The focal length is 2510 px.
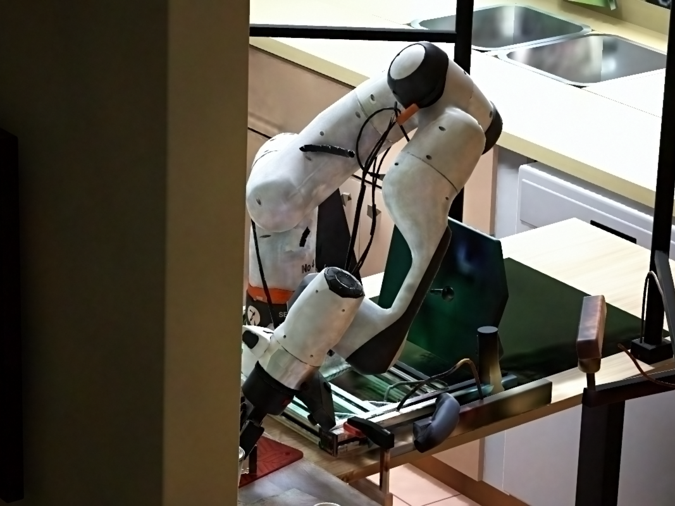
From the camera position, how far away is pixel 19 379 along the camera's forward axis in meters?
3.153

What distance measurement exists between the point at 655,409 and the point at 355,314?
156.2 centimetres

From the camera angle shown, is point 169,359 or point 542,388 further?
point 542,388

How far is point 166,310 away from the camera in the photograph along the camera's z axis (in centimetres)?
285.4

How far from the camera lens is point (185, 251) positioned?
111.95 inches

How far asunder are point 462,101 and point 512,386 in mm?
566

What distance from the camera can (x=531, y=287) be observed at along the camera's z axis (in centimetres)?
465.9

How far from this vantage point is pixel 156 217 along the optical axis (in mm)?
2829

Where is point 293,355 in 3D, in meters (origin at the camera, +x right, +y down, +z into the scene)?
(-0.064, 0.152, 3.703)

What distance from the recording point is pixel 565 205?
5.218 m

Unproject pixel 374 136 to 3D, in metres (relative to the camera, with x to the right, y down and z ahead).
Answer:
(0.059, -0.185, 4.001)

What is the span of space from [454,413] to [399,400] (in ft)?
0.431

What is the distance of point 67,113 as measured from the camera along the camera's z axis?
2951 millimetres

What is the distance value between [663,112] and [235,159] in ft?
5.019

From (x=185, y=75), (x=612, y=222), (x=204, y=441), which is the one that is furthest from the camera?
(x=612, y=222)

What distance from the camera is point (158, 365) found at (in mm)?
2888

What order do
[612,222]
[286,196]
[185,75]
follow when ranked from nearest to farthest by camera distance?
[185,75], [286,196], [612,222]

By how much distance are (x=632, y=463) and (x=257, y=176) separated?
1.520 meters

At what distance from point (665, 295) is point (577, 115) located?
1406mm

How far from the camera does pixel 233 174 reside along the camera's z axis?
285.0 centimetres

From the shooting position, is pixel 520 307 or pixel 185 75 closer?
pixel 185 75

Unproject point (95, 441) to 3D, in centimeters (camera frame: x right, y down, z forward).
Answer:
(-29.4, 22.8, 304.7)

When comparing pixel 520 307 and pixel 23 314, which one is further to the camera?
pixel 520 307
